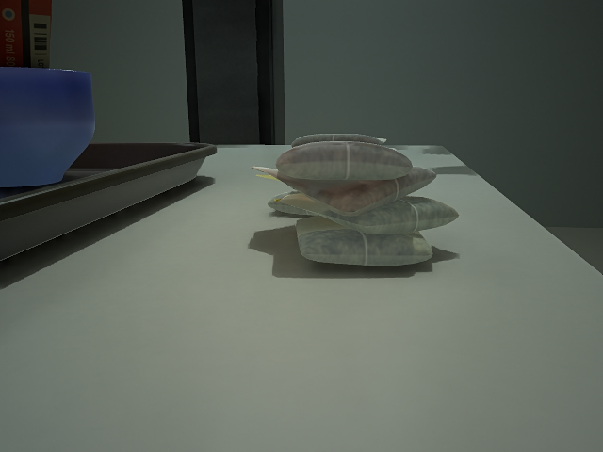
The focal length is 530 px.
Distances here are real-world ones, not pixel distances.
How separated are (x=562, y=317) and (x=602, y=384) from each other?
0.029 m

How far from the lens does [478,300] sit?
0.126 meters

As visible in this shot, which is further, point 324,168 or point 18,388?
point 324,168

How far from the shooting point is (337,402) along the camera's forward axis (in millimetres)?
83

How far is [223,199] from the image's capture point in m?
0.269

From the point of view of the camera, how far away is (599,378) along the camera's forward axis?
9.0cm

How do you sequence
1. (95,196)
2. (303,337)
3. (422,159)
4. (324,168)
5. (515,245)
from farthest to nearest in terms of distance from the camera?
(422,159)
(95,196)
(515,245)
(324,168)
(303,337)

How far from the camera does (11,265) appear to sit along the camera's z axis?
158 mm

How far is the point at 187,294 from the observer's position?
13.2 cm

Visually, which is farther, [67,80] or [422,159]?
[422,159]

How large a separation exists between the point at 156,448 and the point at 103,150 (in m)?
0.335

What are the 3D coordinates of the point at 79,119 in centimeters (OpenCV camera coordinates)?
(-12.3, -5.9, 29.6)

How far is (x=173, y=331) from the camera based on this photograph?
11.0cm

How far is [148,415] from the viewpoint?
0.080 meters

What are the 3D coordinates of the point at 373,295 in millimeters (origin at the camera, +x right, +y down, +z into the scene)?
(18, 17, 131)

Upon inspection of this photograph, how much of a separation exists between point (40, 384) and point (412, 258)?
0.097 metres

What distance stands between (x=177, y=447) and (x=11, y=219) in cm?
10.6
